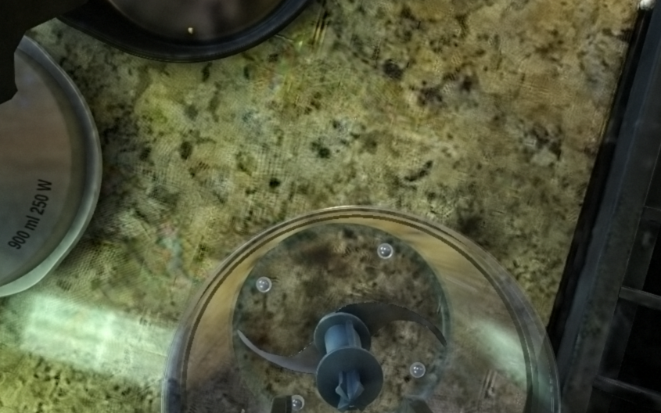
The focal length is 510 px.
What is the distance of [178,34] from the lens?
26.8cm

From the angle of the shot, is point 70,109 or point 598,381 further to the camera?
point 598,381

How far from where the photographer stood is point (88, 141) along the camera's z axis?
244 mm

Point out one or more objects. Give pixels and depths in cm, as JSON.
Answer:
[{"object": "grate", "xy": [622, 258], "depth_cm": 26.7}]

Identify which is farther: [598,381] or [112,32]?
[598,381]

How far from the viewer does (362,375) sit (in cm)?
20.8

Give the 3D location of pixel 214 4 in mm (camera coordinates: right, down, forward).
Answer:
(-61, -107, 268)

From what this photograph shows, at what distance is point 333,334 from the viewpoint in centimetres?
24.2

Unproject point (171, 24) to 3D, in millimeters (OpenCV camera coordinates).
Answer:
(-84, -96, 267)

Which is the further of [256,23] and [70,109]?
[256,23]

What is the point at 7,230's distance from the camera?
0.720 ft

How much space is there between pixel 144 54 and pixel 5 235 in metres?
0.103

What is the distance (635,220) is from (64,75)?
0.963 feet

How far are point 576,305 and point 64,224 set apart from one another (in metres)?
0.262

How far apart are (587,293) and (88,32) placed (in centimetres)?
28.0

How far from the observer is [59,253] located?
244mm

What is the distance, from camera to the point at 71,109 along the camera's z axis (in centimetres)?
23.9

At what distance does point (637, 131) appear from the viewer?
0.267 meters
